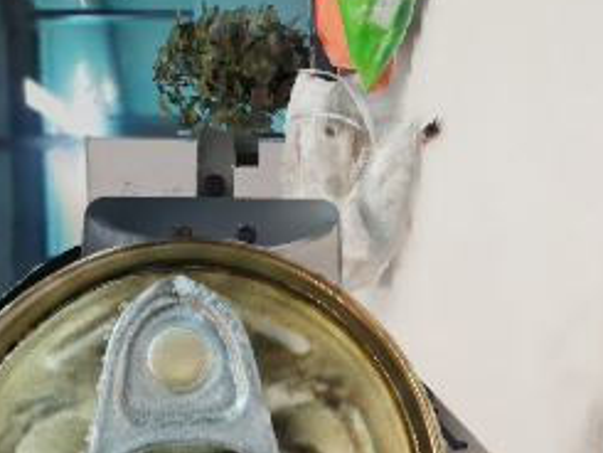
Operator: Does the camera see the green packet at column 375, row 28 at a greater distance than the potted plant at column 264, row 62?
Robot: nope
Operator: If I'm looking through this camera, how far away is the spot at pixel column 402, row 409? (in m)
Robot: about 0.075 meters
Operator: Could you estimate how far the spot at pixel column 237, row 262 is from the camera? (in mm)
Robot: about 77 millimeters
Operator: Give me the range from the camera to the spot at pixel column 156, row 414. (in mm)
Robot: about 71 millimeters
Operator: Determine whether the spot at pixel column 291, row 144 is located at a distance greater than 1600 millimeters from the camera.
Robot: nope
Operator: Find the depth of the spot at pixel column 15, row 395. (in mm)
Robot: about 71 millimeters
